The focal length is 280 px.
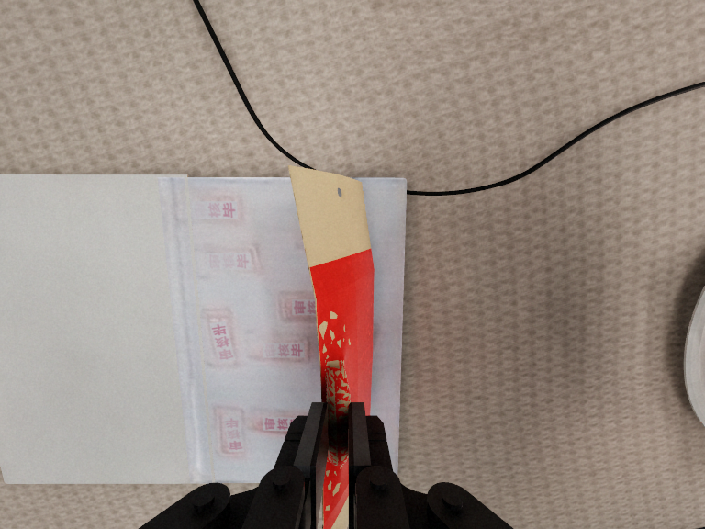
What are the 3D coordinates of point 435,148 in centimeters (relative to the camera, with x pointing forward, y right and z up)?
(17.6, 5.1, 7.2)

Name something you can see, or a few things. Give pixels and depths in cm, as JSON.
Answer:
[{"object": "black cable", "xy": [558, 151], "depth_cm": 17.3}]

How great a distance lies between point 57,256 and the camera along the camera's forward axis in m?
0.178

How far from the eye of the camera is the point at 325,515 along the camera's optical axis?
13.2 cm

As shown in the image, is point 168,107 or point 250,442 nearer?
point 168,107

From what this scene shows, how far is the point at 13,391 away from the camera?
19.3cm

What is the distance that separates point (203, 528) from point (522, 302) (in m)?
0.199

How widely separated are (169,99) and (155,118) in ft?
0.047

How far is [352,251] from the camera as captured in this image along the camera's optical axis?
0.479 feet

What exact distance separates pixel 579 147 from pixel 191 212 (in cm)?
24.2

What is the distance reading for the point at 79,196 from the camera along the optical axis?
172mm

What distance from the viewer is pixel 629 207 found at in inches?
7.17

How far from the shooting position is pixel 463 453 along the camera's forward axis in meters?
0.211

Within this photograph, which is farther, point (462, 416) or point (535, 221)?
point (462, 416)

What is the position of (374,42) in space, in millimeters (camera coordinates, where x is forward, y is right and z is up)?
(166, 13, 129)

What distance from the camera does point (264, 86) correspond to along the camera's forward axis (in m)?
0.170

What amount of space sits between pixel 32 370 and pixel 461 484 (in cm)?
31.3

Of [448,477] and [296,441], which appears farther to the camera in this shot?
[448,477]
